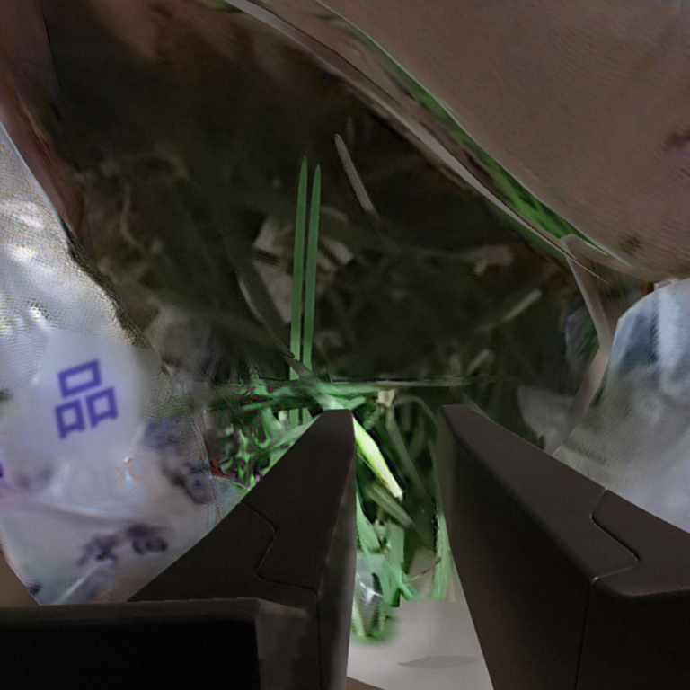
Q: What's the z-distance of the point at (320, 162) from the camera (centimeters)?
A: 44.9 centimetres
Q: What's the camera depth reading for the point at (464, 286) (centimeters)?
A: 46.0 centimetres
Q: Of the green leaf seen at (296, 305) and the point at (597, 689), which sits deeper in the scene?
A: the green leaf seen at (296, 305)
